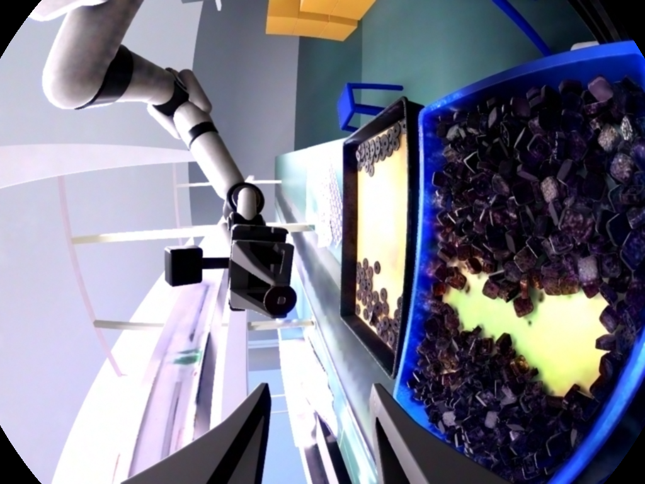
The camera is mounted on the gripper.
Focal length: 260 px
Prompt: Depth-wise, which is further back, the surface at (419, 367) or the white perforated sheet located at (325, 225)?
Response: Farther: the white perforated sheet located at (325, 225)

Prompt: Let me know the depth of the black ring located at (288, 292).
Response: Estimated at 21.2 centimetres.

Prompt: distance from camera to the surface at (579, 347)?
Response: It's about 13.0 centimetres away.

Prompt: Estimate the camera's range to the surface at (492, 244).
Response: It's 22.8 centimetres away.

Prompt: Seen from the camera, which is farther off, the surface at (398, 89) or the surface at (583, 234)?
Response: The surface at (398, 89) is the farther one.

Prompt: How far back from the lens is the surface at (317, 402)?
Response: I'd estimate 112.3 centimetres.

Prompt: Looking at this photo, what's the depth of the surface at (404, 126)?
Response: Somewhere near 41.4 centimetres.

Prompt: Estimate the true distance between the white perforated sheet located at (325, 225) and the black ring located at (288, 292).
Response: Approximately 77.9 centimetres.

